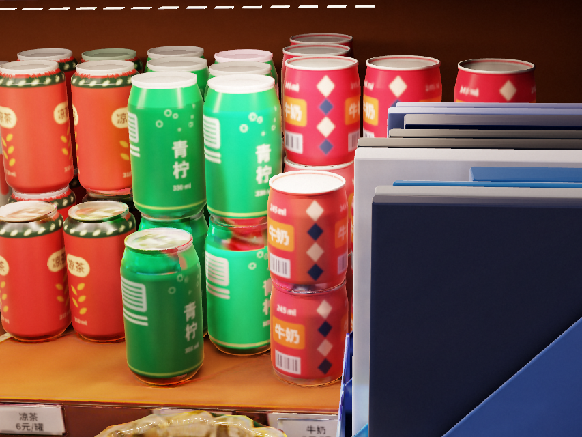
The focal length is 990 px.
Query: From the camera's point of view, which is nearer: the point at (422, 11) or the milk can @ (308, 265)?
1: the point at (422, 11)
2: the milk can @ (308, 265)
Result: 2
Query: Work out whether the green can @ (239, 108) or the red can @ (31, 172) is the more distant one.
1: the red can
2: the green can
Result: 1
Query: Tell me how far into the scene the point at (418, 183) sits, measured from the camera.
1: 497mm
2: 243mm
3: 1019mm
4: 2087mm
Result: 1
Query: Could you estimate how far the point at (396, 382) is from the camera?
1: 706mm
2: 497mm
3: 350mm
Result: 2
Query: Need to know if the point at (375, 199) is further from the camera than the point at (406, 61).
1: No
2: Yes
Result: 1
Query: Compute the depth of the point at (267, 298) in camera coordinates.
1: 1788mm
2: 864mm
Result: 2
